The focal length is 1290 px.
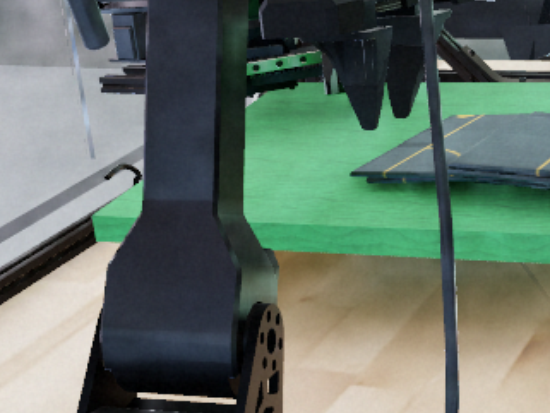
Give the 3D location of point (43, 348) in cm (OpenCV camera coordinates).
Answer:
(-16.9, 10.4, 94.9)

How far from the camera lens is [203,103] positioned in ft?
1.97

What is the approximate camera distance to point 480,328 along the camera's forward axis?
90.1 cm

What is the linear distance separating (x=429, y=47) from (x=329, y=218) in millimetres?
321

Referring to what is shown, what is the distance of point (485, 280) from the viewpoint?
3.212 ft

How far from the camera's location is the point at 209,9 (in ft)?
1.98

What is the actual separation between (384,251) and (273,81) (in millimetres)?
304

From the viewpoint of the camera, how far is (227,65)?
60.7 centimetres

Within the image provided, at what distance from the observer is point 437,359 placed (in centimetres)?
86.3

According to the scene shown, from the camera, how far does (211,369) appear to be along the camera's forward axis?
1.926ft

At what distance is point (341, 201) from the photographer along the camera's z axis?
898 mm

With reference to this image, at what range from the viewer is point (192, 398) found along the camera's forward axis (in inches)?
33.40

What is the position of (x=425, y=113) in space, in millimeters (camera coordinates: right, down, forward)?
(126, -77, 1083)

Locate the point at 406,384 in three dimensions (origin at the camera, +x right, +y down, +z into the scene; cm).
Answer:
(8.6, 11.6, 83.3)
